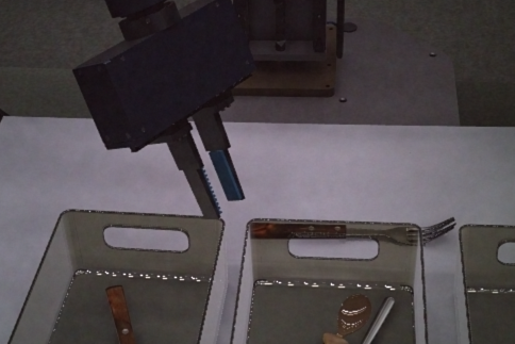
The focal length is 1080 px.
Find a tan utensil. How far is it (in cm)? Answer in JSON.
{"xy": [353, 309], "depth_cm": 96.3}
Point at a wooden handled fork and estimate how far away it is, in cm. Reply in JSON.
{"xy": [437, 235], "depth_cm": 103.7}
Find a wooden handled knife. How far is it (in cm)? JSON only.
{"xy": [114, 304], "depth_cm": 98.8}
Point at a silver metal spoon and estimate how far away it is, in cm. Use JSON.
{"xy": [388, 300], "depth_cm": 97.3}
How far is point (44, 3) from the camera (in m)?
2.83
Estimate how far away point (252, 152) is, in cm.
118.4
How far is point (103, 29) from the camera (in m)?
2.71
